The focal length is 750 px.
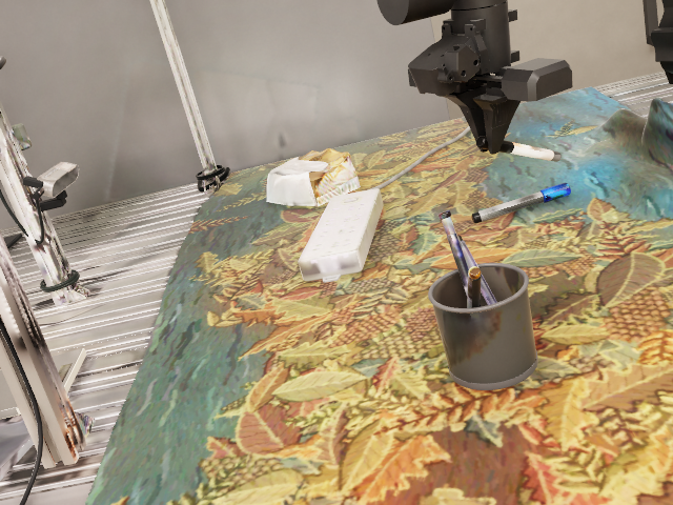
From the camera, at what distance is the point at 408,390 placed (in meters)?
0.661

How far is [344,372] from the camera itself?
71.5cm

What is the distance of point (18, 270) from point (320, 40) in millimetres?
696

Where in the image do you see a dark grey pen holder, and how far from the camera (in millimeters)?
[486,358], 618 millimeters

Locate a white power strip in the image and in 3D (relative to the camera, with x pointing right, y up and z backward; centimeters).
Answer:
[354, 233], at (2.4, 2.5, -96.6)

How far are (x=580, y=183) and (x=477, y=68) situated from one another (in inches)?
13.74

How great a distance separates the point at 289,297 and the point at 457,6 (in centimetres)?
38.1

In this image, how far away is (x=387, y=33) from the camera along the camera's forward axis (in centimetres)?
144.6

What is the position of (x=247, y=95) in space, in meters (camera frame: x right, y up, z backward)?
(-0.177, 0.312, -1.493)

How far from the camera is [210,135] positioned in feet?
5.003

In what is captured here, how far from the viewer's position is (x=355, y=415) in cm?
64.7

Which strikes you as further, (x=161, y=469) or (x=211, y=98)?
(x=211, y=98)

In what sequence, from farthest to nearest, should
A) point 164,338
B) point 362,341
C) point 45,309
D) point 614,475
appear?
point 45,309 > point 164,338 > point 362,341 > point 614,475

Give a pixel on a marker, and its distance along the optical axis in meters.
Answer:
(532, 152), 0.852 meters

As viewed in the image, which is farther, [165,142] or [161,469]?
[165,142]

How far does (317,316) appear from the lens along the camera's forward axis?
839 millimetres

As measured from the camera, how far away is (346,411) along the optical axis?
655mm

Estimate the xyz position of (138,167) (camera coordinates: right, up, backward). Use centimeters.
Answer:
(-40.9, 17.5, -155.2)

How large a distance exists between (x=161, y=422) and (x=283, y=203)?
0.582 m

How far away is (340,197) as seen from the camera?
111.7 centimetres
